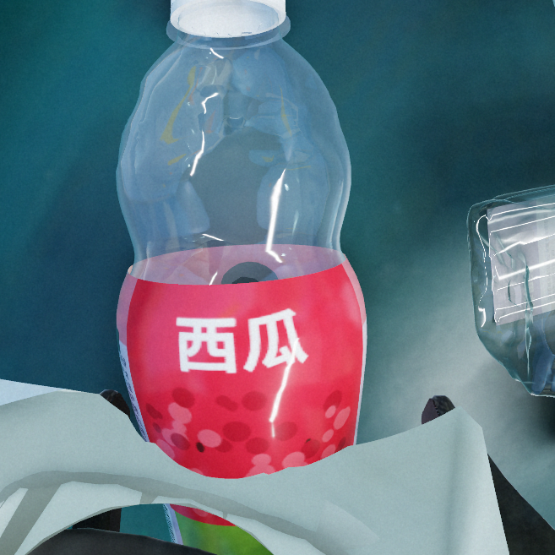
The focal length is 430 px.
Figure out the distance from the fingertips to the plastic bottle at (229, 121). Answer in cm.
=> 7.8
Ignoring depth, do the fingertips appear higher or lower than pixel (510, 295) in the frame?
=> lower
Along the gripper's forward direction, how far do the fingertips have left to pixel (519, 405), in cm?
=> 2.0
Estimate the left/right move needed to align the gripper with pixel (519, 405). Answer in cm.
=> right: 10.2
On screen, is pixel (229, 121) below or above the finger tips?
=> above
